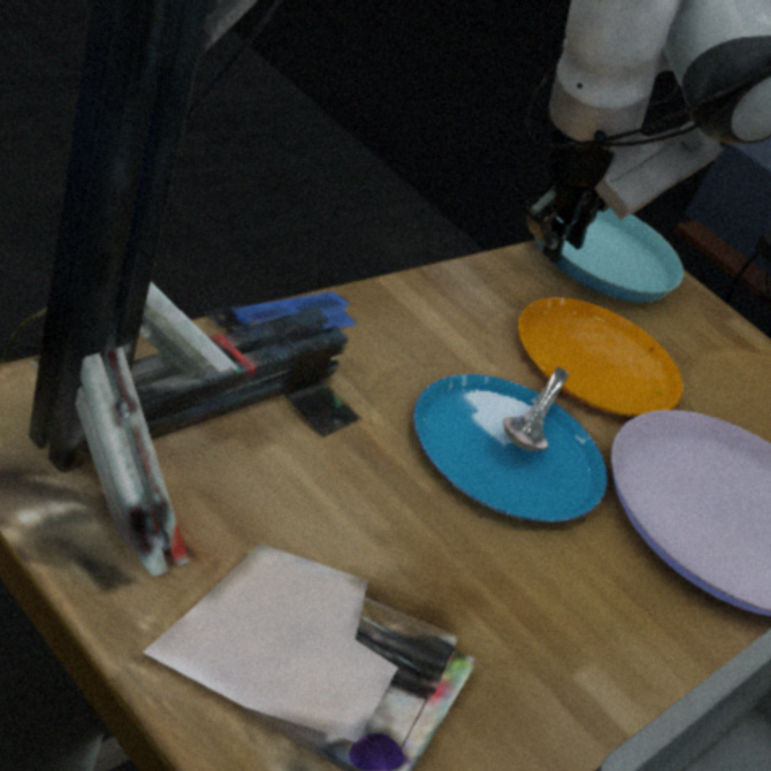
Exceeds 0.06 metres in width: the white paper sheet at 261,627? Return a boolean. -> true
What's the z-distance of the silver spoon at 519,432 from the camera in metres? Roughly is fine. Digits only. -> 0.98
